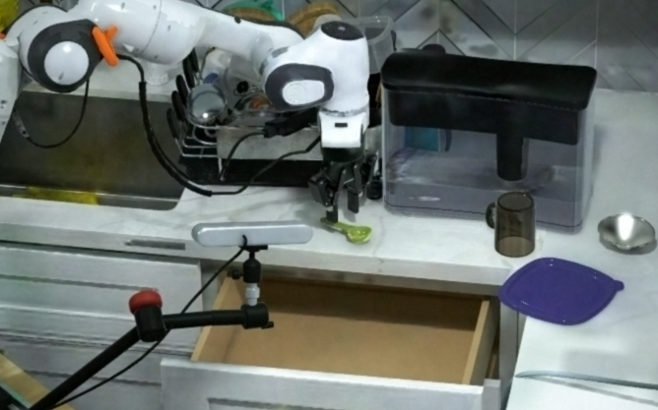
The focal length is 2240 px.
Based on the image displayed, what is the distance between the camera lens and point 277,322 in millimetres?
3951

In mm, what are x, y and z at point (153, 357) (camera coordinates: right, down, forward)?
(-310, 269, 3950)

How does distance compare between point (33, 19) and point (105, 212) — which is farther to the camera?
point (105, 212)

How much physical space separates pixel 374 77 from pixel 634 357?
2.656ft

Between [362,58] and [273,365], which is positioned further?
[273,365]

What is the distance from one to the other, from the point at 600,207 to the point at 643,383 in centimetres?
57.4

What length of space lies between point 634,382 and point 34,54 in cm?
102.9

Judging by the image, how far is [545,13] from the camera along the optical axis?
414.7cm

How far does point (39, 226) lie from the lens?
3.845m

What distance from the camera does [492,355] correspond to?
3.983 m

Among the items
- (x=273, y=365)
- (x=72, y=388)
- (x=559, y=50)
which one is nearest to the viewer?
(x=72, y=388)

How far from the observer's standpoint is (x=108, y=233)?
12.544ft

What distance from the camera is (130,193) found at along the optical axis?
4.363 meters

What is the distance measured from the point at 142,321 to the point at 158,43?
0.505 metres

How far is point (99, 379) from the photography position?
4.009 meters

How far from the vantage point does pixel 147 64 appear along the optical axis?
14.234ft

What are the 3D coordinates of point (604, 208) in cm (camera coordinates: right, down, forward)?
(47.3, 0.7, 385.0)
